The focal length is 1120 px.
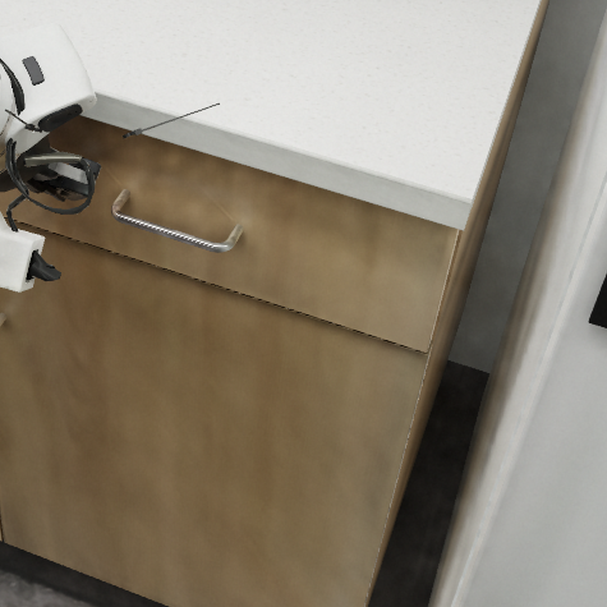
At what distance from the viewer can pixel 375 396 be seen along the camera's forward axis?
40.02 inches

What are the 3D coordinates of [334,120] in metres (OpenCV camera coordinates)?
(0.024, -0.139, 0.850)

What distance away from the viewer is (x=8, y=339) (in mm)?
1145

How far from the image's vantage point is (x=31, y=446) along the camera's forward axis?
4.167ft

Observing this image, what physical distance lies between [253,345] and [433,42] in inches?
12.34

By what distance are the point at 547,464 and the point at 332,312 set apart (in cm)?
27.7

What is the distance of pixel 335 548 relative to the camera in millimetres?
1203

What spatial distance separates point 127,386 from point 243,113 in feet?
1.270

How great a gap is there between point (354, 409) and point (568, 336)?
0.412 m

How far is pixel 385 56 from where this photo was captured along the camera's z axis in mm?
915

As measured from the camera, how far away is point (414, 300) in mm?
911

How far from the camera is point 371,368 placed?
0.992 m

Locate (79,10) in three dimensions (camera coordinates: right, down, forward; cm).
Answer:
(-18.8, -24.5, 91.9)

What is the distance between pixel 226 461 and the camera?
116.3 centimetres

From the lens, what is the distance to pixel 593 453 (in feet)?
2.312

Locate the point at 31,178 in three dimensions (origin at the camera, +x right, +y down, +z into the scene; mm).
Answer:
(-199, -91, 814)
